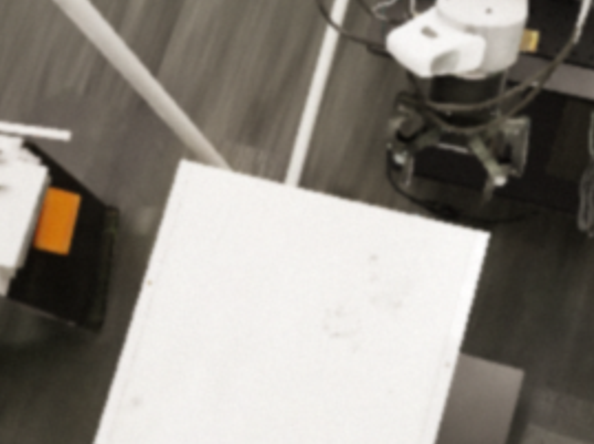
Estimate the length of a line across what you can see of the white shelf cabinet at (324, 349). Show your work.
True size ≈ 30.9 cm
Edges: (140, 293), (447, 387)
Apparent size = sqrt((447 - 140)^2 + (387 - 293)^2) = 321 px
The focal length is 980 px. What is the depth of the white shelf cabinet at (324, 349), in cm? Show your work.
Depth = focal length * true size / apparent size = 980 * 30.9 / 321 = 94.3 cm
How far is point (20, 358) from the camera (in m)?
2.452
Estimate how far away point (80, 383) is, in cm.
241.6
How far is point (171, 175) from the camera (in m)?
2.473
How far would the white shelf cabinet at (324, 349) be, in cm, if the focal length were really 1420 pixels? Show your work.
Depth = focal length * true size / apparent size = 1420 * 30.9 / 321 = 136.7 cm
